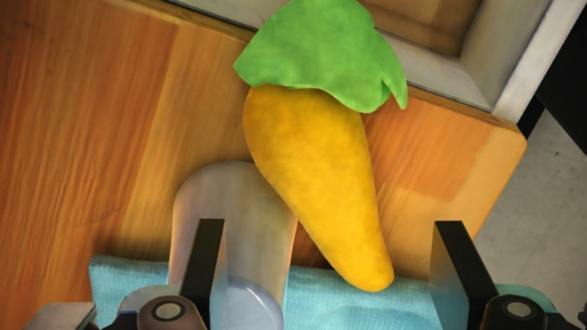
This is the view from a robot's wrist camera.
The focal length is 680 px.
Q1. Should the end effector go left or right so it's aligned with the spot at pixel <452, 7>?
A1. Right

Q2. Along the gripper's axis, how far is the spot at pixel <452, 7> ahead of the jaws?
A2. 15.3 centimeters

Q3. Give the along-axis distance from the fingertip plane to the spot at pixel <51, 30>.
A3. 7.1 centimeters

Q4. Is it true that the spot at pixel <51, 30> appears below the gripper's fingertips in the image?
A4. No

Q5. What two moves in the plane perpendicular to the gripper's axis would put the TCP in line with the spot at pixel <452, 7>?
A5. 6.3 centimeters to the right, 3.8 centimeters up

